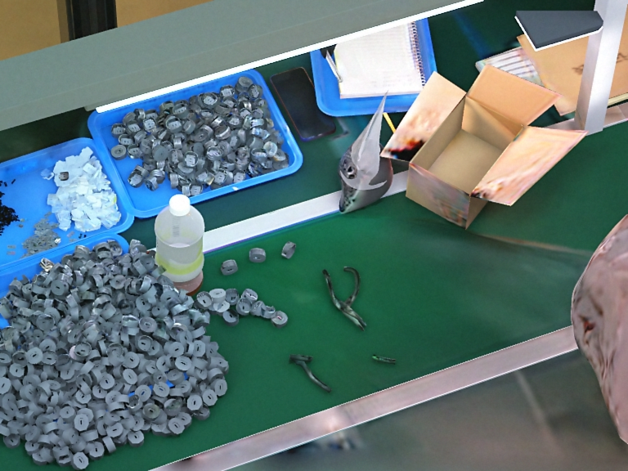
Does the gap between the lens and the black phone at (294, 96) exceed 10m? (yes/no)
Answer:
No
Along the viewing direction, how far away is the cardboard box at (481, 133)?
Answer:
About 4.32m
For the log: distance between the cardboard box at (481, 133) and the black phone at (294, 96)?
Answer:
About 0.35m
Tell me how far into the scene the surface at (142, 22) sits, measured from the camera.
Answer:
About 3.07m
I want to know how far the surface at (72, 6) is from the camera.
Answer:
About 4.75m
